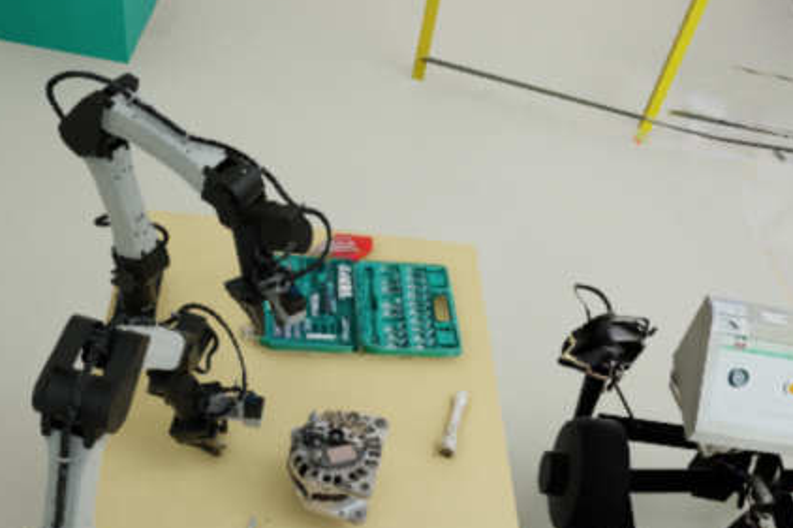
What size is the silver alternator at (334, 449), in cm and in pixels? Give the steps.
True size ≈ 16.1 cm
Edges: (319, 512), (344, 413)
Size in pixels = √((344 - 319)² + (512 - 413)²) = 102 px
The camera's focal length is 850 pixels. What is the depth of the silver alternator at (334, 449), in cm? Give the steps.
Depth = focal length · true size / size in pixels = 850 · 16.1 / 102 = 134.2 cm
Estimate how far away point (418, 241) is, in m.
1.910
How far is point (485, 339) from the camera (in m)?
1.755
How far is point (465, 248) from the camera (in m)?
1.930
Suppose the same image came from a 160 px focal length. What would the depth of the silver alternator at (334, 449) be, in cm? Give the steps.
Depth = focal length · true size / size in pixels = 160 · 16.1 / 102 = 25.3 cm
